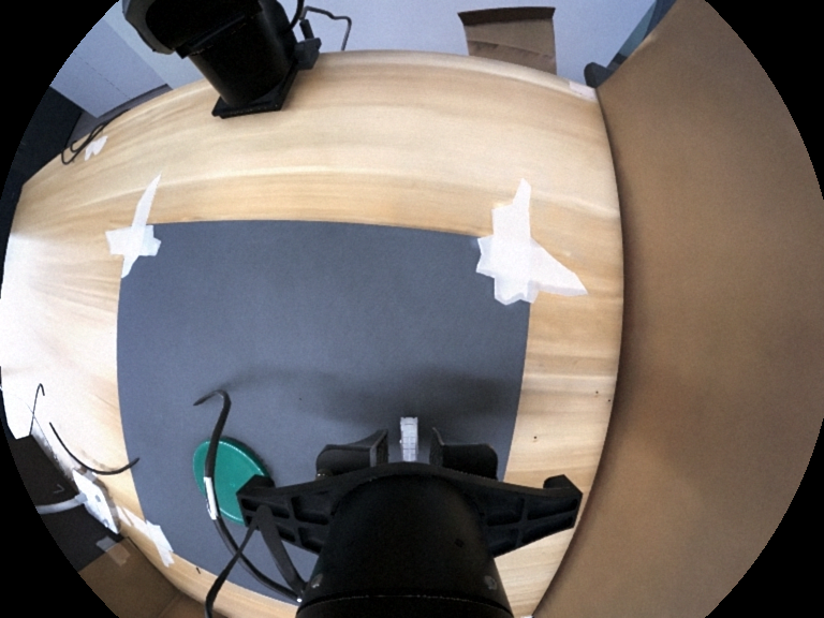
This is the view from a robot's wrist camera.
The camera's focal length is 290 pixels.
Input: How far to the side of the end effector does the point at 598,177 lie?
Output: Right: 167 mm.
Input: If the hand keeps moving straight where it points, how far until the fingertips are level with the point at 598,177?
Output: Roughly 19 mm.
Input: depth from camera for the point at 99,341
Output: Roughly 201 mm.
Input: Ignoring left-right and up-down, how far ahead of the fingers along the gripper's axis is the point at 598,221?
Output: Roughly 19 mm.
Input: Distance and direction, both horizontal and vertical, from the gripper's aim to the point at 99,341?
Output: Left: 365 mm; up: 52 mm.
Input: In the image, to point at the point at 598,177, up or down for the end effector?
Output: Up.
Input: Which way is the point at 598,221 from the gripper, left or right?
Output: Right.
